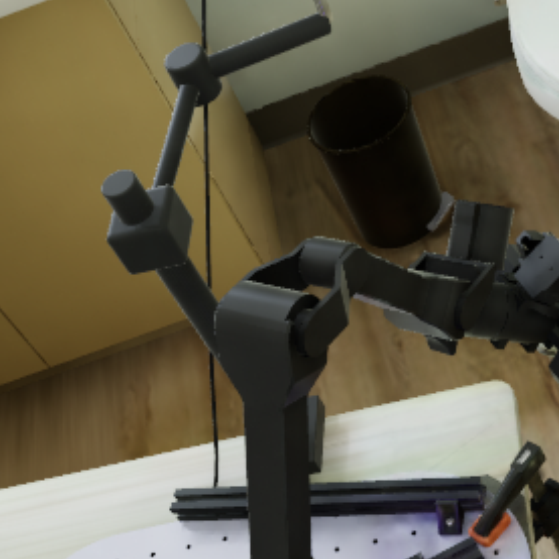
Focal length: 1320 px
> Before I pick it up, is the black waste bin wider than 0.3 m? (yes/no)
no
> how big is the black waste bin lengthwise
(Unit: m) No need to be exact.
0.3
